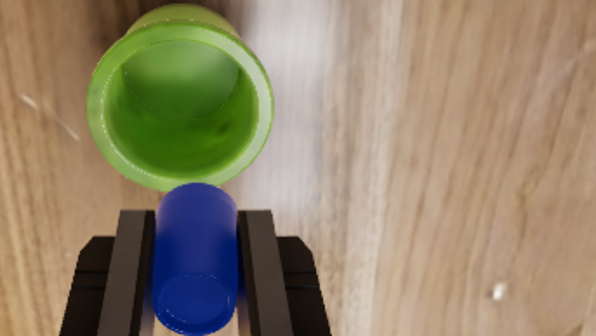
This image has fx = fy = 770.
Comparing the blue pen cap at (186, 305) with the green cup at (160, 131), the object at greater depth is the green cup.
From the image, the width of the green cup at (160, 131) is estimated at 5.2 cm.
